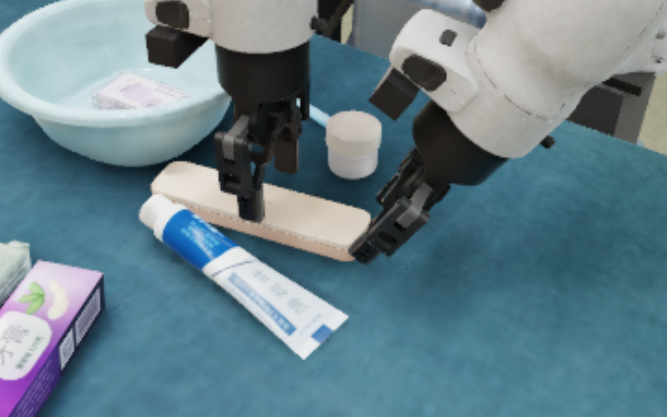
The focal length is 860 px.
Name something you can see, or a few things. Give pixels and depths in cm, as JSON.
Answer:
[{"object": "small round jar", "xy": [364, 164], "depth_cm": 83.4}, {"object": "beige toothbrush case", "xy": [275, 236], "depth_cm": 76.4}]

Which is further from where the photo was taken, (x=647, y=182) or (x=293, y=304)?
(x=647, y=182)

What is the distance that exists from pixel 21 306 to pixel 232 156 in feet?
0.622

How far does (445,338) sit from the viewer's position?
69.0 cm

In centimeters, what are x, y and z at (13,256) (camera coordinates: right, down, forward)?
(-25.8, 3.8, 71.1)

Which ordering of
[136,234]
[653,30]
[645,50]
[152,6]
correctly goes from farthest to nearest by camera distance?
[645,50] → [136,234] → [152,6] → [653,30]

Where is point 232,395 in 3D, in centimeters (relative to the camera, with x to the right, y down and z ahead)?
(-7.3, 13.5, 64.1)

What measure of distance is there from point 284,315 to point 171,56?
22.1 cm

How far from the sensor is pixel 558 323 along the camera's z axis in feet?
2.315

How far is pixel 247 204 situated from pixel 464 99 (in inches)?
8.72

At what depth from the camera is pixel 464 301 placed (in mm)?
722

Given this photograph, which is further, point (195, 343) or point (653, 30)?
point (195, 343)

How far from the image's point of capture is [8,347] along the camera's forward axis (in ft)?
2.034

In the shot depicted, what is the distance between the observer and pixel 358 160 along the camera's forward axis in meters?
0.828

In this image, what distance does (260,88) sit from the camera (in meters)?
0.662

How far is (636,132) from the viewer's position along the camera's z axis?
3.733 feet

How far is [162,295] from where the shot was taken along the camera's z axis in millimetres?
716

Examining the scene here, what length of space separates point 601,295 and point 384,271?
0.607ft
